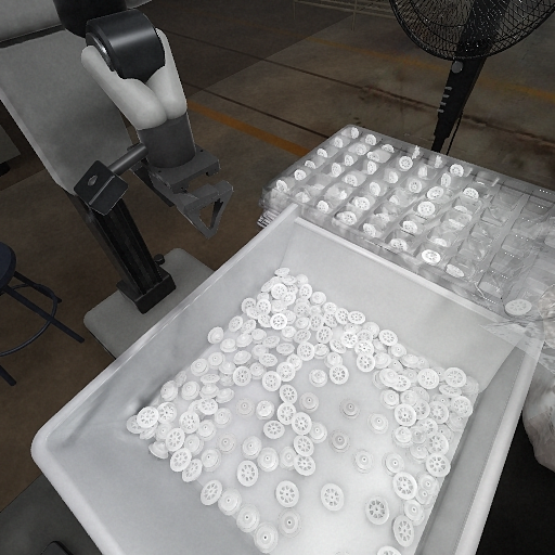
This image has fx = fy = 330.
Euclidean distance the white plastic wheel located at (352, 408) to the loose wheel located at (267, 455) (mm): 130
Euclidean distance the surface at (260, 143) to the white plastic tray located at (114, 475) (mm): 2216
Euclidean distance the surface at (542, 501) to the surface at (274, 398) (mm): 348
